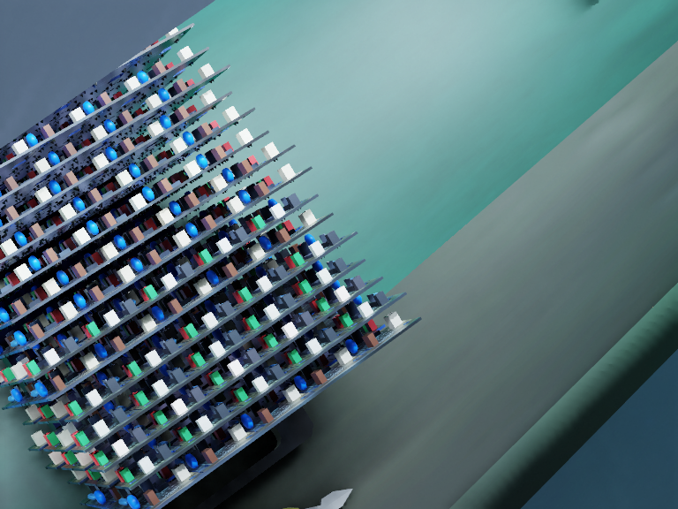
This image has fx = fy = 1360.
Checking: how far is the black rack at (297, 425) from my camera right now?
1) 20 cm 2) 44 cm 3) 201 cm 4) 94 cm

4) 94 cm

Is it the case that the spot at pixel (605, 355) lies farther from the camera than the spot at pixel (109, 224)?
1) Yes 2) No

1) Yes

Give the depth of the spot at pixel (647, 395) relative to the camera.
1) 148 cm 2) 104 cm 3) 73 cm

2) 104 cm

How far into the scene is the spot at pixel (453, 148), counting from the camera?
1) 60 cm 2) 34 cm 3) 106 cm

3) 106 cm

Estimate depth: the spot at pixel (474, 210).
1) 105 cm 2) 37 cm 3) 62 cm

1) 105 cm

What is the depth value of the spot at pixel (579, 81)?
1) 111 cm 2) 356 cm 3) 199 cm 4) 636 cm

1) 111 cm

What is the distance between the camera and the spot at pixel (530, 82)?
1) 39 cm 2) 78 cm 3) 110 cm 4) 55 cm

3) 110 cm

